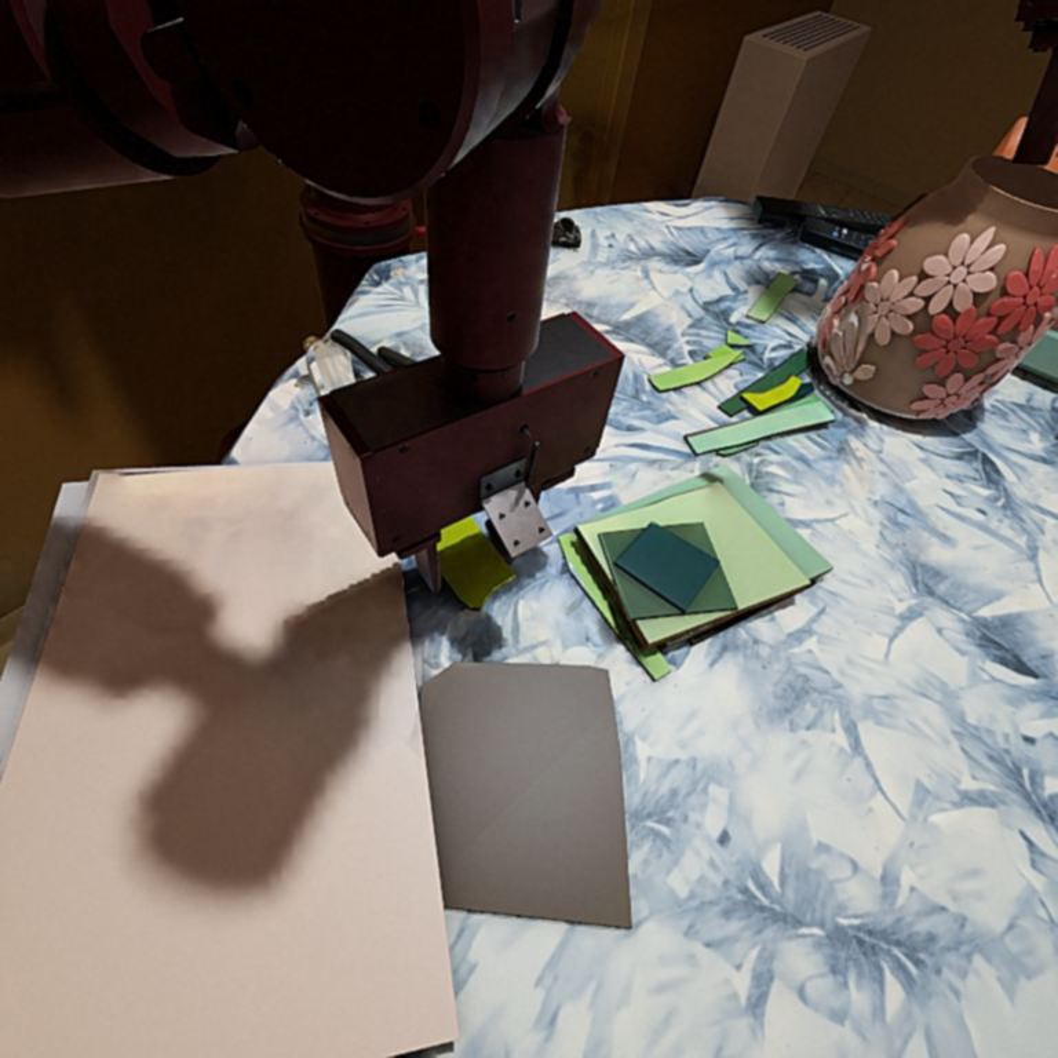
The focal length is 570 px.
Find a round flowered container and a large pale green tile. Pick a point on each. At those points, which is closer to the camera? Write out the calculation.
Round flowered container: at (934, 288), depth: about 45.6 cm
Large pale green tile: at (763, 582), depth: about 39.1 cm
Compare the depths: 39.1 < 45.6
Closer to the camera: large pale green tile
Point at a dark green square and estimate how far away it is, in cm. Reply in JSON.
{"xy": [642, 609], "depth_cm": 36.3}
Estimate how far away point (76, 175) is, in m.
0.182
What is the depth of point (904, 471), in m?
0.507
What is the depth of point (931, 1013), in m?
0.278
